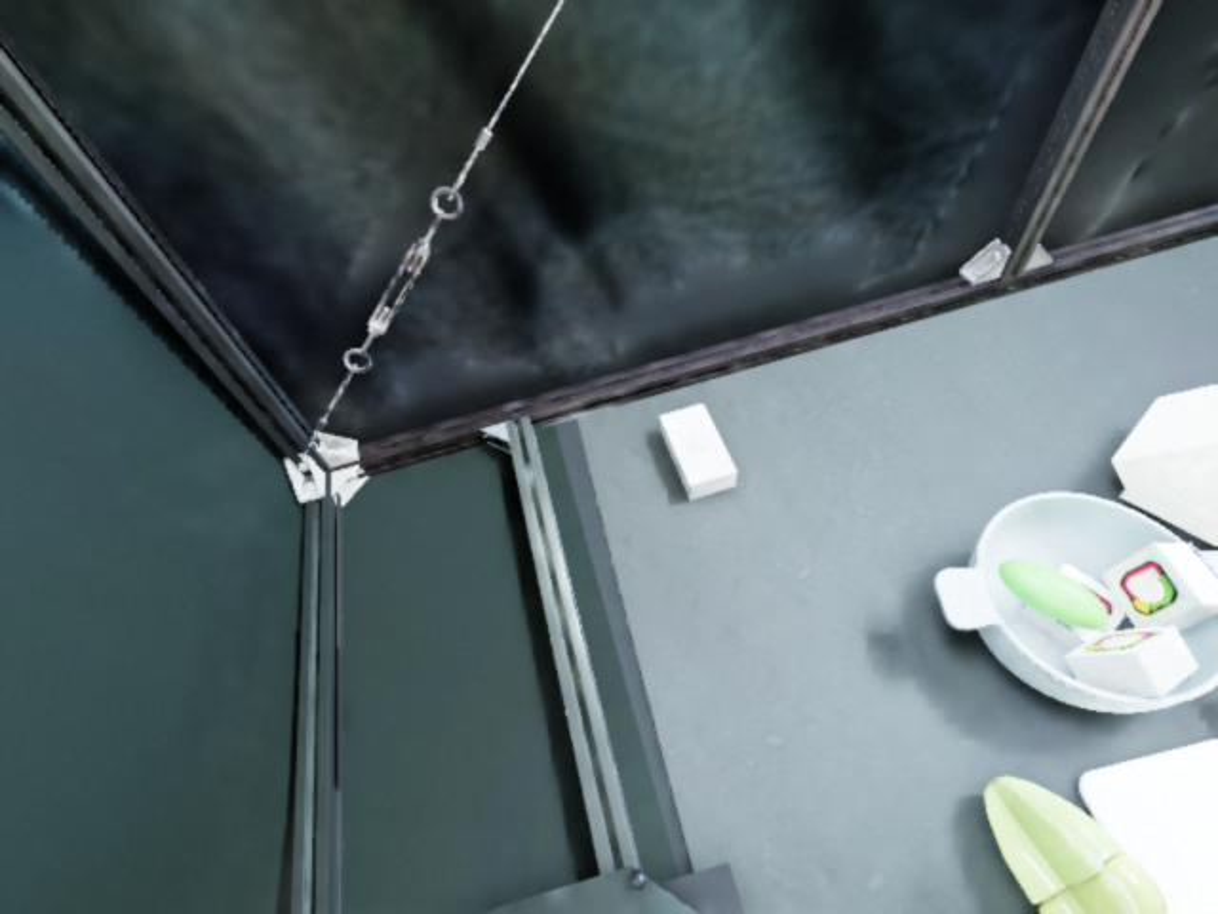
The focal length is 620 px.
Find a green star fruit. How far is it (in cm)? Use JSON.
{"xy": [1036, 852], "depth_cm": 29.2}
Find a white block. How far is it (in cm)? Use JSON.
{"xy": [710, 456], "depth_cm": 45.4}
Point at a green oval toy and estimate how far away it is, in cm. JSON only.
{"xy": [1074, 600], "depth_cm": 33.9}
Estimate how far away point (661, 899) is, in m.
0.287
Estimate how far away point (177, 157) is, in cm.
31.7
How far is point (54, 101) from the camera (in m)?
0.274
